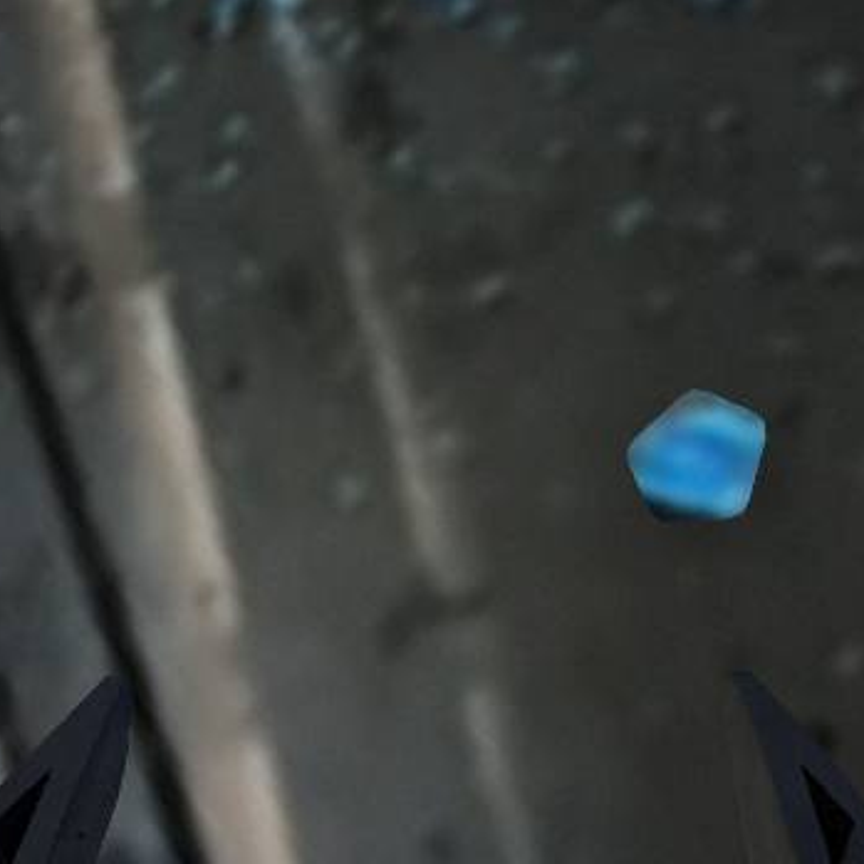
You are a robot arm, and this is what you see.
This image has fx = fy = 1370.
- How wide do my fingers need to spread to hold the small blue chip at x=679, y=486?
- 1.6 cm
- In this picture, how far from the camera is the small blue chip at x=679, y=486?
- 17.4 cm
